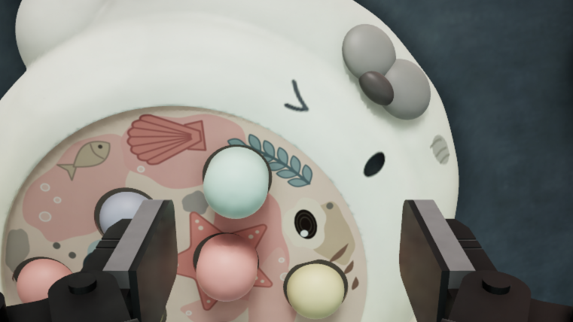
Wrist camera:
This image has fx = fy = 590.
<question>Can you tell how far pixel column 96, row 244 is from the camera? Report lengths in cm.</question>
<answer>Relative to the camera, pixel column 96, row 244 sits at a depth of 22.1cm.</answer>
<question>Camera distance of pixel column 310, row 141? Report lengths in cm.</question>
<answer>The distance between the camera and pixel column 310, row 141 comes out to 20.7cm.</answer>
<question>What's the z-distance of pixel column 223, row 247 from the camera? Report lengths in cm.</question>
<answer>Pixel column 223, row 247 sits 21.2cm from the camera.</answer>
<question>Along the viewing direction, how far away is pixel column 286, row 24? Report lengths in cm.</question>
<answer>From the look of it, pixel column 286, row 24 is 20.9cm from the camera.</answer>
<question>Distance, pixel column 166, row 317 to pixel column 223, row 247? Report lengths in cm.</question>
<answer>Measured in 3D, the distance from pixel column 166, row 317 to pixel column 223, row 247 is 4.6cm.</answer>
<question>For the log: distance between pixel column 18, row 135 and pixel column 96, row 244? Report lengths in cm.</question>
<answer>Between pixel column 18, row 135 and pixel column 96, row 244, the distance is 4.8cm.</answer>
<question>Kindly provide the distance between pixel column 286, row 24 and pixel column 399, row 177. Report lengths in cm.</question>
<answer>Measured point to point, pixel column 286, row 24 and pixel column 399, row 177 are 7.0cm apart.</answer>
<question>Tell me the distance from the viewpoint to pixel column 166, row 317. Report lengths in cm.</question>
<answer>The distance between the lens and pixel column 166, row 317 is 23.4cm.</answer>
